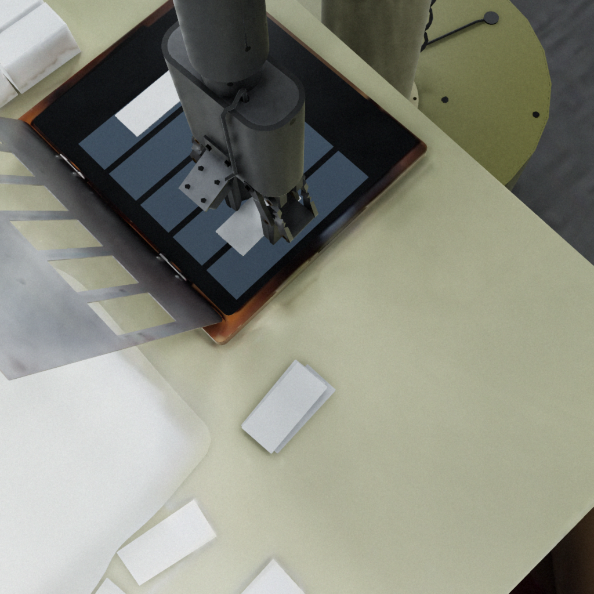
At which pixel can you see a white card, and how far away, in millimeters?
(278, 415), 603 millimeters

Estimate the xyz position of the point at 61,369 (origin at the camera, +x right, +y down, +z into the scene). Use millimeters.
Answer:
(-207, 64, 620)

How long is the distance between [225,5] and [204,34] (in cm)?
2.5

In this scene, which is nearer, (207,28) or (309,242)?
(207,28)

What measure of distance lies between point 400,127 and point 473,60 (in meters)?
0.69

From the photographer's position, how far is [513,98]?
4.117 feet

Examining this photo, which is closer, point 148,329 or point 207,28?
point 207,28

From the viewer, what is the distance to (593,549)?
3.721ft

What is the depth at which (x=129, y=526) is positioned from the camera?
0.58 m

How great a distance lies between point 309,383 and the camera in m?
0.61

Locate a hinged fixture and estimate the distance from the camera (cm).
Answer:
(353,122), 68.2 cm

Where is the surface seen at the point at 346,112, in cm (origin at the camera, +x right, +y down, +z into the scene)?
(4.8, -18.0, 68.6)

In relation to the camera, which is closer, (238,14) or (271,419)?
(238,14)

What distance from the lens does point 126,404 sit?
611 mm

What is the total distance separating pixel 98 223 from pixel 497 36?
967mm

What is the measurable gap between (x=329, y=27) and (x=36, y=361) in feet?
2.48

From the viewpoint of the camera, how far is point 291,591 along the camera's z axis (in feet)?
1.85

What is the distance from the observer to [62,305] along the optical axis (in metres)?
0.48

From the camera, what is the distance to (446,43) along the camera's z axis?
1.29 metres
